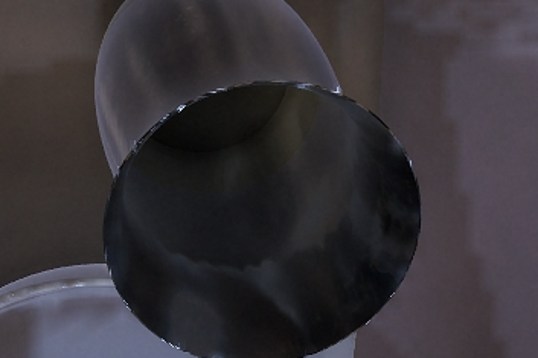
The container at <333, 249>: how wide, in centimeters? About 7.0 centimeters across.
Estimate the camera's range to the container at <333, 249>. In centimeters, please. Estimated at 20.9 centimeters.
